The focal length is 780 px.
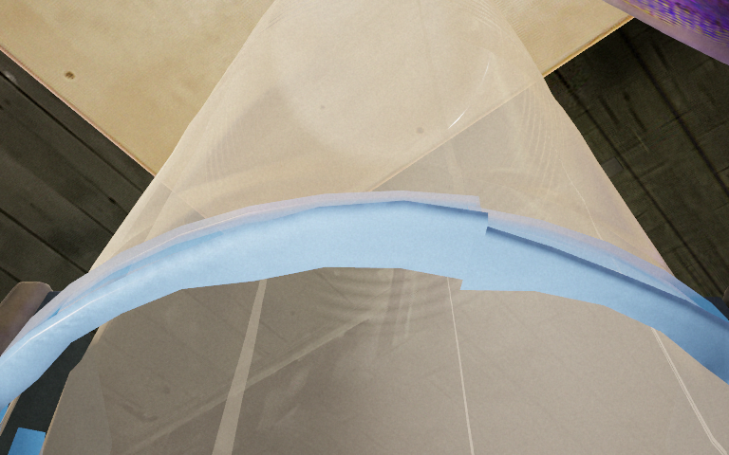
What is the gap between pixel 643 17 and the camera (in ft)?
0.621

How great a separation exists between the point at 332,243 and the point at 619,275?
0.016 meters

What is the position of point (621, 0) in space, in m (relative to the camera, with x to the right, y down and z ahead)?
(0.062, -0.055, 0.187)

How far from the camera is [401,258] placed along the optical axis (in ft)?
0.137

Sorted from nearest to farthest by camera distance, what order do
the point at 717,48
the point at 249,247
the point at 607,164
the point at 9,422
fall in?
the point at 249,247 < the point at 9,422 < the point at 717,48 < the point at 607,164

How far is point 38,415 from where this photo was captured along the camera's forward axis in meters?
0.069

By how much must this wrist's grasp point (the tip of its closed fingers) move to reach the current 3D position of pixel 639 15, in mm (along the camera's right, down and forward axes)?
(64, -67, 105)

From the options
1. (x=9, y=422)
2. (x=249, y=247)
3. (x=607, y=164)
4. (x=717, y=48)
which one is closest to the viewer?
(x=249, y=247)

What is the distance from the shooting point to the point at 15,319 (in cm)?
7.3

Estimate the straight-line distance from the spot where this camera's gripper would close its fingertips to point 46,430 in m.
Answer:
0.034

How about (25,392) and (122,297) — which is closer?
(122,297)

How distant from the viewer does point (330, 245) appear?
4.1 centimetres

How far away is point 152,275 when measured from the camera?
1.64 inches

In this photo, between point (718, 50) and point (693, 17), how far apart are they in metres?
0.015

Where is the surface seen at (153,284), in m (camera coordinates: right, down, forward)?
(-0.012, 0.003, 0.043)

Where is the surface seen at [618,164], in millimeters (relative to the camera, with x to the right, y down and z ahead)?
(435, -108, 1335)

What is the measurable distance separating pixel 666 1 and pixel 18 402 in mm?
162

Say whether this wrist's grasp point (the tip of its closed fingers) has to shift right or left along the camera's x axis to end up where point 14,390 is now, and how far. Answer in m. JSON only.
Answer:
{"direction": "left", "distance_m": 0.024}

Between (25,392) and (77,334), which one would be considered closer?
(77,334)

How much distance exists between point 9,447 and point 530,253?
1.83 inches

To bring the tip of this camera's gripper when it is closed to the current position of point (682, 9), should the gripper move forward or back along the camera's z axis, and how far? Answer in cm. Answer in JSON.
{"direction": "forward", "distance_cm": 9.2}

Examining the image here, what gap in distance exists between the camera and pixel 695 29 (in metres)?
0.182

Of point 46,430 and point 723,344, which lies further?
point 46,430

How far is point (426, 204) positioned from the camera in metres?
0.041

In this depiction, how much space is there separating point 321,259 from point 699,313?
0.022 metres

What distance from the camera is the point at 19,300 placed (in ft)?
0.249
